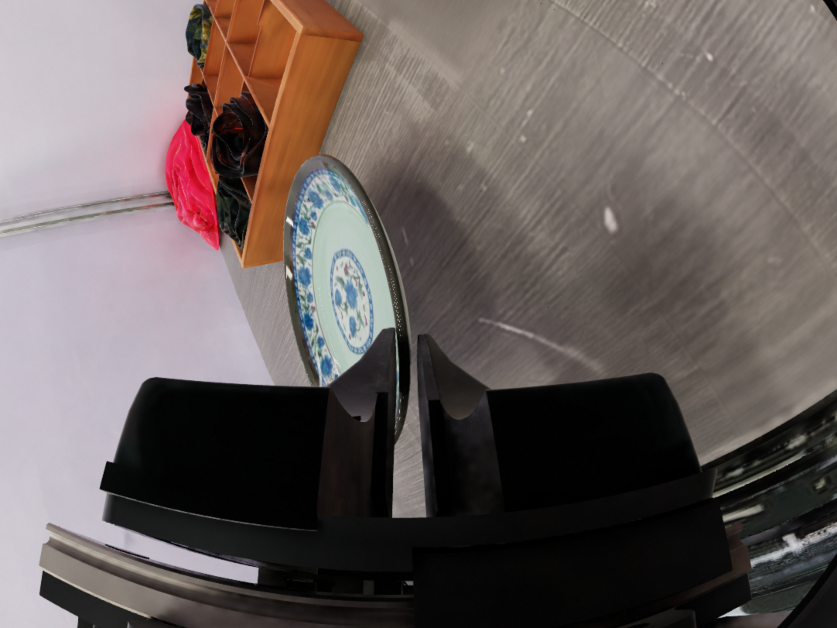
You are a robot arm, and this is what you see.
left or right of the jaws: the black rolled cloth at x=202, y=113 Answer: Horizontally, the black rolled cloth at x=202, y=113 is offset from the gripper to the left.
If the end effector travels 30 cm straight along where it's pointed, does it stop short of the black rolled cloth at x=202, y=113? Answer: yes
